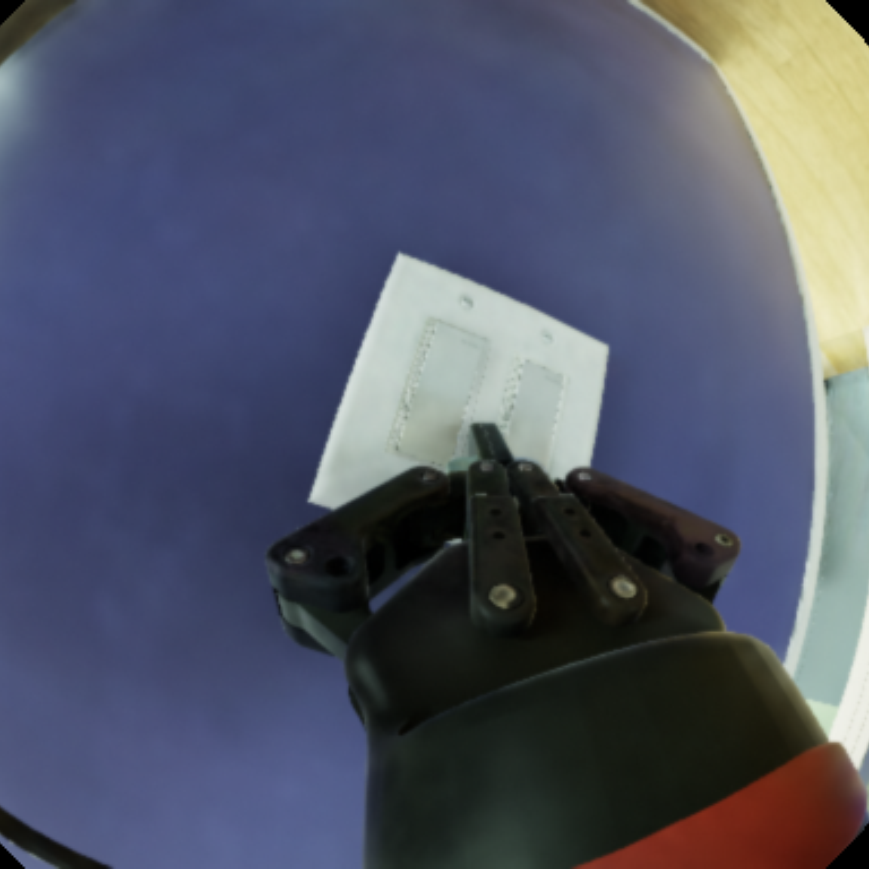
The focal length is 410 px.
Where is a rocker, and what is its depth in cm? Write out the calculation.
Position in the image: (444, 367)
Opposite edges: (422, 459), (461, 331)
Size in pixels = sqrt((461 - 422)^2 + (459 - 331)^2) = 134 px
Physical size: about 6.1 cm
Depth = focal length * physical size / size in pixels = 410 * 6.1 / 134 = 18.7 cm
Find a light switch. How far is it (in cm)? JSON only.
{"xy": [480, 313], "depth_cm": 19.1}
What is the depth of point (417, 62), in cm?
22.2
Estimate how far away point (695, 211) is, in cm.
29.0
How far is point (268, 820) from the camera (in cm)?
13.0
